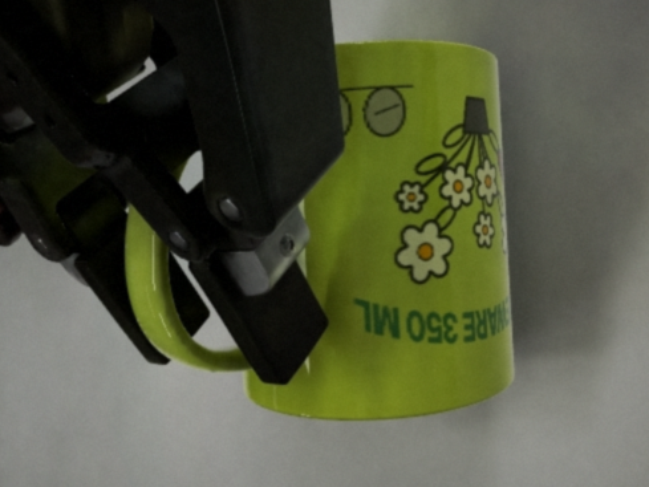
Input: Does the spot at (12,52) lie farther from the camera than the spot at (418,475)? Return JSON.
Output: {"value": false}
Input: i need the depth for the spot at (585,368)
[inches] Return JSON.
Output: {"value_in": 8.0}
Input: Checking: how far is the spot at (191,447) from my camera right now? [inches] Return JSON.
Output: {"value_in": 13.6}
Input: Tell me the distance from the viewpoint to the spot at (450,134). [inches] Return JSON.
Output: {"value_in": 6.5}
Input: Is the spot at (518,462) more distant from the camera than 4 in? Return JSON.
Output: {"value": true}
